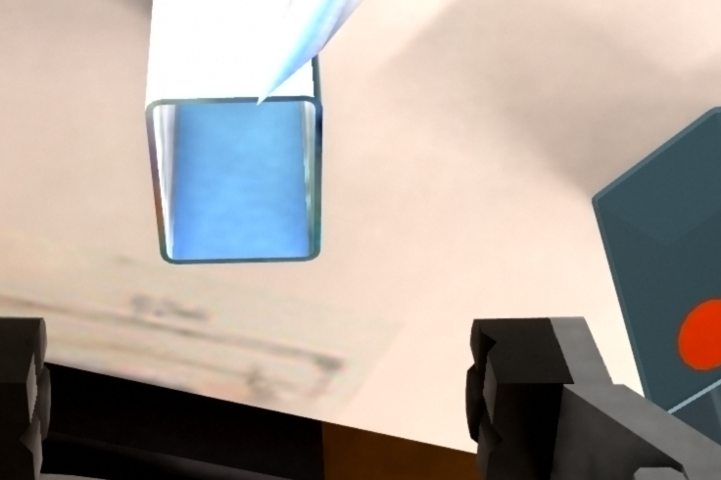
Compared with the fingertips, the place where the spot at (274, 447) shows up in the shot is lower.
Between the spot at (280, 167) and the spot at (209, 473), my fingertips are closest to the spot at (280, 167).
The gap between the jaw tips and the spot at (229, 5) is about 8 centimetres.
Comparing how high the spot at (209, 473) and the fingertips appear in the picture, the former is lower.
